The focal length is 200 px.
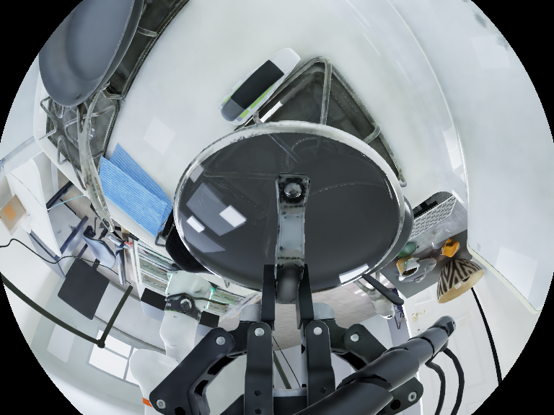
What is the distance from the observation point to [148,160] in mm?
265

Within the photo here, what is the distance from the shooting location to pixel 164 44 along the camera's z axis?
0.515 ft

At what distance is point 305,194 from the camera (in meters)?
0.100

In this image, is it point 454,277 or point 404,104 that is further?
point 454,277

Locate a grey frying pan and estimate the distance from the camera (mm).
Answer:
[98,78], 134 mm

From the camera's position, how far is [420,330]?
3.810ft

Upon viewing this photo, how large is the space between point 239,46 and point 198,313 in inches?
25.55

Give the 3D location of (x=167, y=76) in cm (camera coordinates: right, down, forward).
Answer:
(-14.2, -17.1, 18.6)

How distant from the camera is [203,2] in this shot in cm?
12.7

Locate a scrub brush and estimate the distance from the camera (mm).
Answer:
(279, 65), 135 mm

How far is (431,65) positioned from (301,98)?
177mm

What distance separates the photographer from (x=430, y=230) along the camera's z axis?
1.865 ft

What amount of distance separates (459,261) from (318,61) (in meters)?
1.067

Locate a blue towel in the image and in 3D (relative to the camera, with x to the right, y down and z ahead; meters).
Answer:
(135, 190), at (-0.255, -0.031, 0.290)

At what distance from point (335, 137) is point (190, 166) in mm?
76

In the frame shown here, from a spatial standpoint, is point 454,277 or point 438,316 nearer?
point 454,277

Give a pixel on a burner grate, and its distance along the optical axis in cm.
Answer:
(325, 104), 17.9 cm

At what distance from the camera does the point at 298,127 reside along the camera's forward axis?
3.25 inches

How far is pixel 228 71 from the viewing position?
0.190m

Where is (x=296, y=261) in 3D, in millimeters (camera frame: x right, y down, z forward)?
(9, 27, 93)
